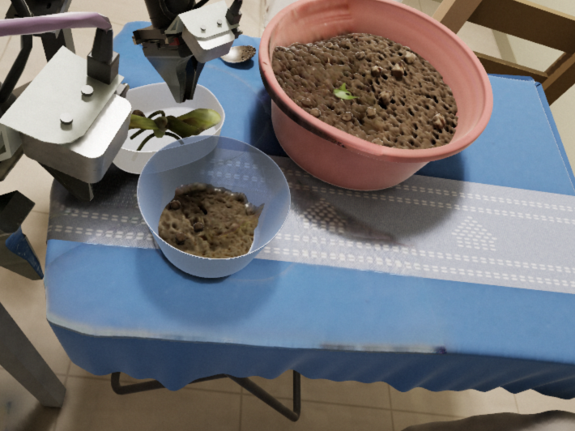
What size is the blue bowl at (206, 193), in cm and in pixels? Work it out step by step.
Physical size ≈ 17.3 cm
Opposite edges: (160, 149), (261, 250)
Size in pixels = √((261 − 160)² + (250 − 149)²) = 143 px
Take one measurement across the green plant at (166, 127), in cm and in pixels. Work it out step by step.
Physical size ≈ 11.7 cm
Opposite edges: (136, 132), (220, 119)
Size in pixels = √((220 − 136)² + (132 − 119)²) = 85 px
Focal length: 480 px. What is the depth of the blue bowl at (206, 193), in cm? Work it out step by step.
Depth = focal length × physical size / size in pixels = 480 × 17.3 / 143 = 58.1 cm
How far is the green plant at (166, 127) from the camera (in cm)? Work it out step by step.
Depth = focal length × physical size / size in pixels = 480 × 11.7 / 85 = 66.1 cm
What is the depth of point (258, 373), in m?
0.657
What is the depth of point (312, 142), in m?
0.608
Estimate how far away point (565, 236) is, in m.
0.698
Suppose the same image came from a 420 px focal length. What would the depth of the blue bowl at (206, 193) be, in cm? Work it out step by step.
Depth = focal length × physical size / size in pixels = 420 × 17.3 / 143 = 50.8 cm
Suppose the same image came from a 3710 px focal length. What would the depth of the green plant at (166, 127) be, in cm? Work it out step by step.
Depth = focal length × physical size / size in pixels = 3710 × 11.7 / 85 = 510.7 cm
